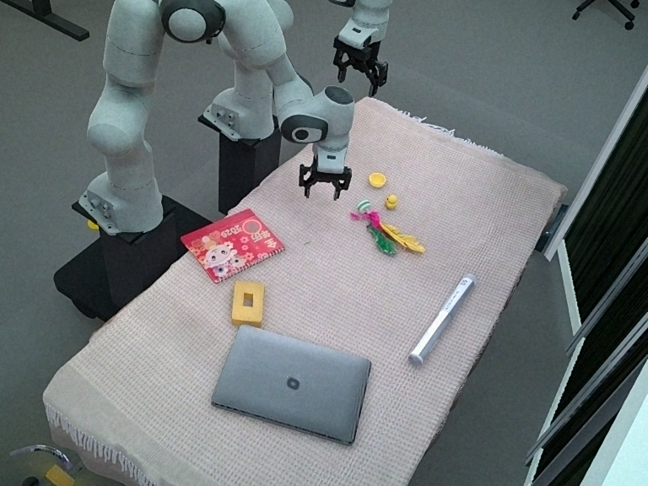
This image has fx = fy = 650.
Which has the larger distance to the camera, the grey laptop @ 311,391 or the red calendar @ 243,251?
the red calendar

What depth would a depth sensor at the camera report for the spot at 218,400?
1.36 m

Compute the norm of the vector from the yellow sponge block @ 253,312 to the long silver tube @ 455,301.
0.50 m

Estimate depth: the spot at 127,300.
1.88 m

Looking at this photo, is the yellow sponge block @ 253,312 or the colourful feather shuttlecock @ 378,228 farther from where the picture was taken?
the colourful feather shuttlecock

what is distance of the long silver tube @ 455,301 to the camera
1.60 m

